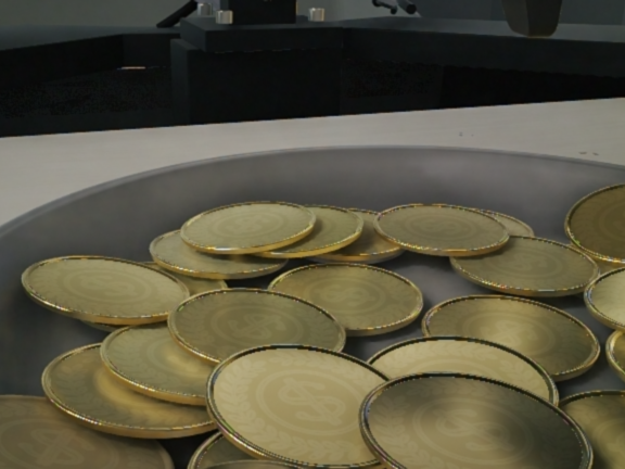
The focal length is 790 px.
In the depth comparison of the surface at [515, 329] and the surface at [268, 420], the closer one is the surface at [268, 420].
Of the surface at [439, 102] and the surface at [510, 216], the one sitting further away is the surface at [439, 102].
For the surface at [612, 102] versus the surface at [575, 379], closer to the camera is the surface at [575, 379].
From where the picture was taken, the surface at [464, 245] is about 0.19 m away.
